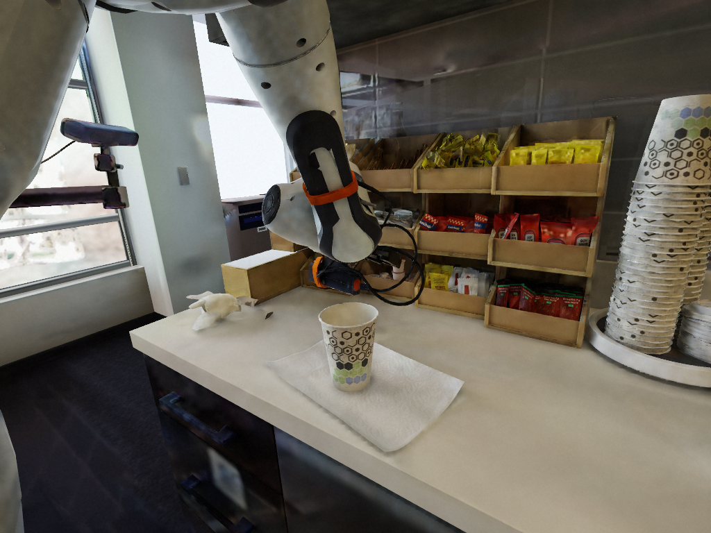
depth of the paper cup at pixel (353, 338) (cm)	49.6
distance from camera to the drawer at pixel (204, 473) (cm)	78.1
the round white tray at pixel (682, 363) distance from lens (cm)	52.2
camera depth of the spot at (231, 356) (cm)	65.6
further back: the spot at (456, 370) or the spot at (403, 172)	spot at (403, 172)
the white rectangular sheet at pixel (405, 393) camera distance (cm)	52.4
camera-nearest of the spot at (696, 132) and the spot at (401, 313)	spot at (696, 132)
